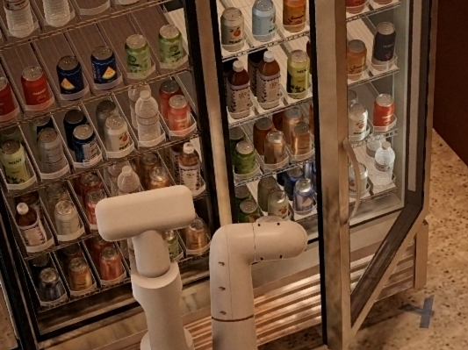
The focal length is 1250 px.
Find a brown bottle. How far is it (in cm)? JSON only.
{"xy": [24, 224], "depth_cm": 351.9}
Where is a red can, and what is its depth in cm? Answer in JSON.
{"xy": [31, 89], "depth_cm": 328.2}
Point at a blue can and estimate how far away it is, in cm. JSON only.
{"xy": [54, 286], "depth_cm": 374.2}
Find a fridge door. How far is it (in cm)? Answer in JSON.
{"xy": [363, 121], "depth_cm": 331.6}
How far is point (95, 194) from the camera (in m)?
3.640
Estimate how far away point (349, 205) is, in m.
3.399
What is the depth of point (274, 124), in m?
3.964
